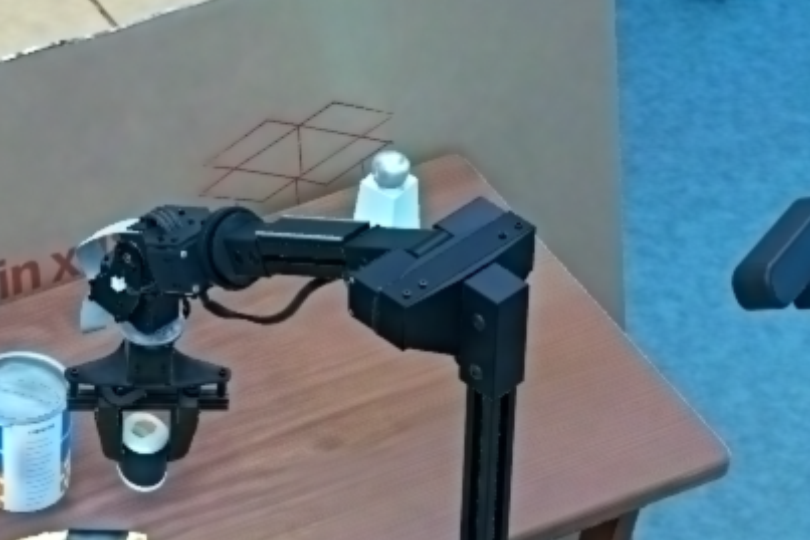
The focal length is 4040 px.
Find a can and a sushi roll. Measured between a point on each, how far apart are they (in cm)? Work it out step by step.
Can: at (21, 466), depth ≈ 251.6 cm
Sushi roll: at (137, 440), depth ≈ 246.4 cm
Offset across the image ≈ 7.5 cm
Depth offset = 251.6 − 246.4 = 5.2 cm
Distance = √(offset across the image² + depth offset²) = √(7.5² + 5.2²) = 9.1 cm
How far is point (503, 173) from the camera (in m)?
2.86
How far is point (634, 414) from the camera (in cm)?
262.7
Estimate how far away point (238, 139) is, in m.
2.74
